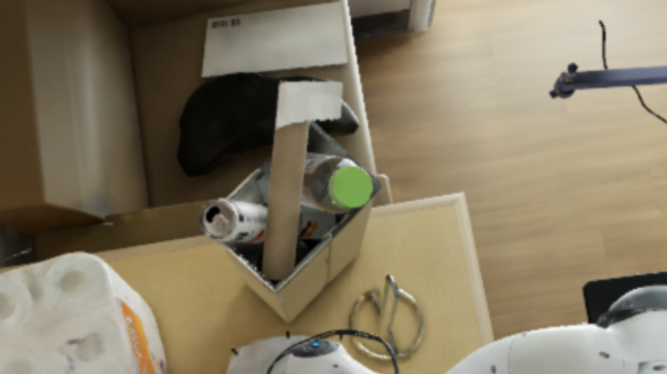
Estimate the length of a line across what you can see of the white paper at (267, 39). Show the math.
Physical size ~ 31.7 cm
Opposite edges: (204, 46), (344, 32)
Apparent size = sqrt((344 - 204)**2 + (46 - 32)**2) = 141 px
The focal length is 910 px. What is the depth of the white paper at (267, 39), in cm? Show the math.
Distance from the camera = focal length * physical size / apparent size = 910 * 31.7 / 141 = 204.6 cm
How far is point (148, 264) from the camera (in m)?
1.667
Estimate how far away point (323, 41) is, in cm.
206.0
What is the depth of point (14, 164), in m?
1.627
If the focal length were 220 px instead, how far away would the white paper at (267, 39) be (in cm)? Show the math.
Distance from the camera = focal length * physical size / apparent size = 220 * 31.7 / 141 = 49.5 cm
